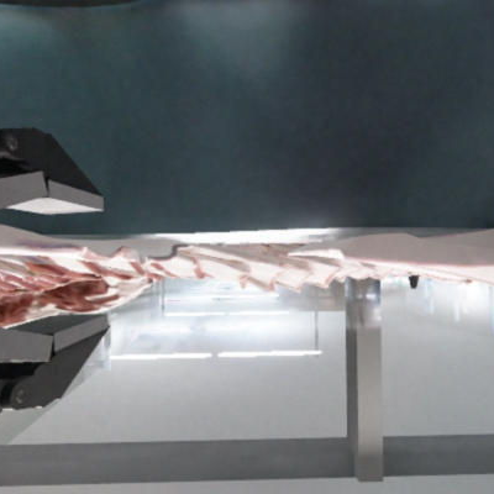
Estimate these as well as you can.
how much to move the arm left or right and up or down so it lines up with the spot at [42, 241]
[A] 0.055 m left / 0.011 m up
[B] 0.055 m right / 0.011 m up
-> [A] 0.055 m left / 0.011 m up
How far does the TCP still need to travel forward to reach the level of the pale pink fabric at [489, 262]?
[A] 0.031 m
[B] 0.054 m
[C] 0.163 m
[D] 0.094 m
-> [D] 0.094 m
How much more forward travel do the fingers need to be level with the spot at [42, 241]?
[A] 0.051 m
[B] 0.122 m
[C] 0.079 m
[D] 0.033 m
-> [A] 0.051 m
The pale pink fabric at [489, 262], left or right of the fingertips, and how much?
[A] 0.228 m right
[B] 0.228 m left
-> [A] 0.228 m right
